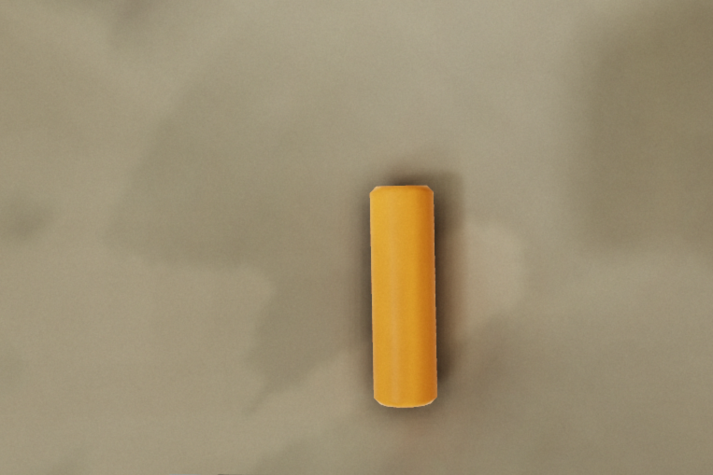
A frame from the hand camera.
Width-wise, the small orange cylinder comes in at 12 millimetres.
At full length, the small orange cylinder measures close to 43 millimetres.
The camera depth at the small orange cylinder is 197 millimetres.
